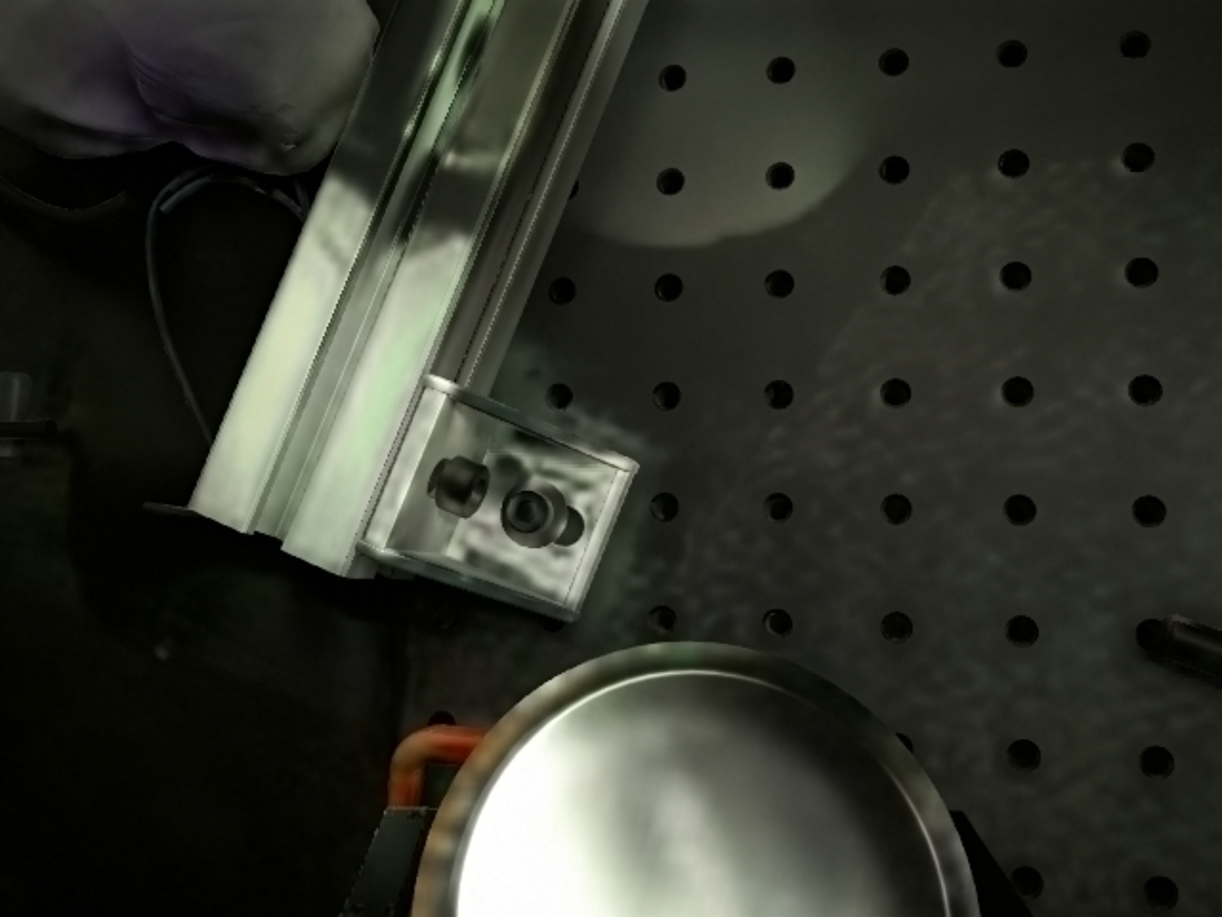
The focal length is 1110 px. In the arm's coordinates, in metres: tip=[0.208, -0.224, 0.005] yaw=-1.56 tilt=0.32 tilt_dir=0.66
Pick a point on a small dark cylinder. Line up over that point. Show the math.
Small dark cylinder: at (1179, 648)
Spot straight below the gripper: (741, 741)
Error right in the image ≈ 0.087 m
Error up in the image ≈ 0.021 m
Image right, in the arm's axes = (cos(yaw), sin(yaw)) = (cos(-1.56), sin(-1.56)) = (0.011, -1.000)
Image up, in the arm's axes = (-sin(yaw), cos(yaw)) = (1.000, 0.011)
Move = error right × image right + error up × image up = 0.087 × (0.011, -1.000) + 0.021 × (1.000, 0.011) = (0.022, -0.087) m
Target = tip + move = (0.208, -0.224) + (0.022, -0.087) = (0.230, -0.311) m
Distance to move = √(0.022² + (-0.087)²) = 0.090 m
Lined up before the move (within 0.02 m)? 0.090 ≥ 0.02, so no
